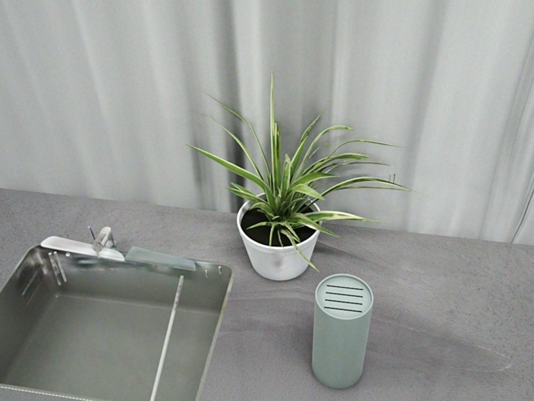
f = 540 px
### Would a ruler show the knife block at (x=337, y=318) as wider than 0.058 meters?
yes

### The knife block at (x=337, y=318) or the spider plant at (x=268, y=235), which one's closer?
knife block

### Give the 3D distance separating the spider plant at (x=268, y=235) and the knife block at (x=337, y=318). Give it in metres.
0.338

